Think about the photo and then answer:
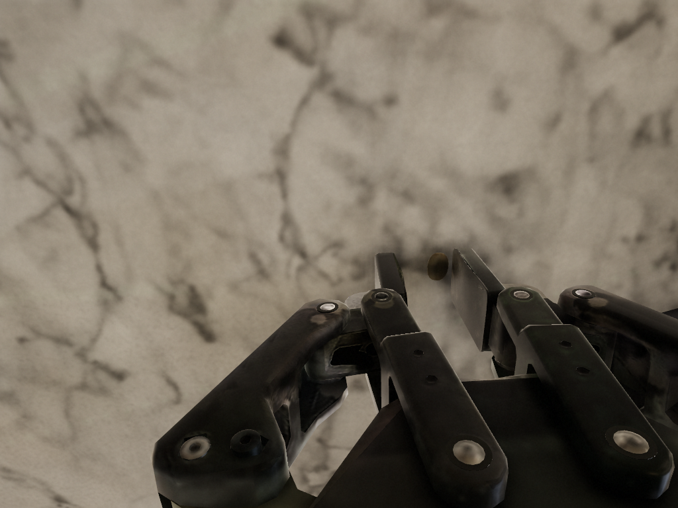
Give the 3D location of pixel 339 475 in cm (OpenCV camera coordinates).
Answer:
(0.0, 3.8, 7.7)

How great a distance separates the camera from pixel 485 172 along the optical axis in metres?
0.164

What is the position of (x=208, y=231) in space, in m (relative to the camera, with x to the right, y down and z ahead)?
(-0.049, -0.009, 0.169)

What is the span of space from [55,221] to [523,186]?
0.568 ft

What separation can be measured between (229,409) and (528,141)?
13.4cm

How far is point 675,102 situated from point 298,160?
133 millimetres

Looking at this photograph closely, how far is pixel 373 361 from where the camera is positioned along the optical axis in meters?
0.125

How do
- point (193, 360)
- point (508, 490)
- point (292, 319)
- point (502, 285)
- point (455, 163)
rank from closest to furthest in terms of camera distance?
point (508, 490)
point (292, 319)
point (502, 285)
point (455, 163)
point (193, 360)

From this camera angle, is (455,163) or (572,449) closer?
(572,449)

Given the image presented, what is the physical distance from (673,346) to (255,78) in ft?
0.454

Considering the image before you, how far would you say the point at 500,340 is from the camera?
12.9 cm

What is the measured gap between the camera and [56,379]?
0.193m

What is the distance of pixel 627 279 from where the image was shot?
0.183 meters

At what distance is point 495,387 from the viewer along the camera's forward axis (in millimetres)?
95

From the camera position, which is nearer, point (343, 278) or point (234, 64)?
point (234, 64)

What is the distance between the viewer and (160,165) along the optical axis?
0.523 feet

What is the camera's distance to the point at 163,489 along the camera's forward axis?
8.0 centimetres
